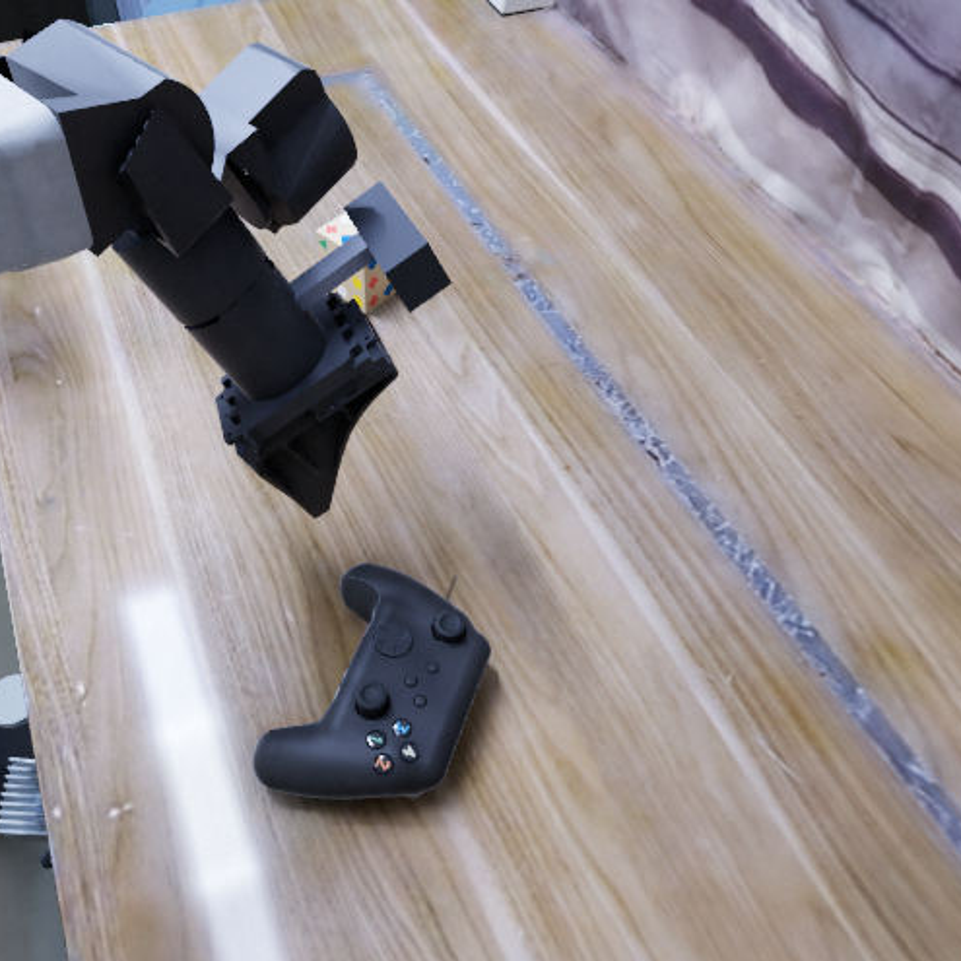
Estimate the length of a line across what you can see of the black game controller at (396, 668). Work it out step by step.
Actual size ≈ 13.6 cm
Opposite edges: (331, 797), (435, 592)
Apparent size = √((435 − 331)² + (797 − 592)²) = 230 px
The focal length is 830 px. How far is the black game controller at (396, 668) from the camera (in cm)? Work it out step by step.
Depth = focal length × actual size ÷ apparent size = 830 × 13.6 ÷ 230 = 49.1 cm
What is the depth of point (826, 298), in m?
0.72
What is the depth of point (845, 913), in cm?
44.9
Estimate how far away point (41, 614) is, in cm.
55.0
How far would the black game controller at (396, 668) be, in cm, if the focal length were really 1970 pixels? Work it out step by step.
Depth = focal length × actual size ÷ apparent size = 1970 × 13.6 ÷ 230 = 116.5 cm
